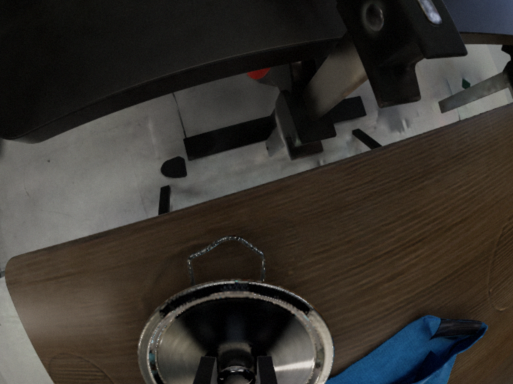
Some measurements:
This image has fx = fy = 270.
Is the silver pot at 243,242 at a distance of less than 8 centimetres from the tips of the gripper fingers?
Yes
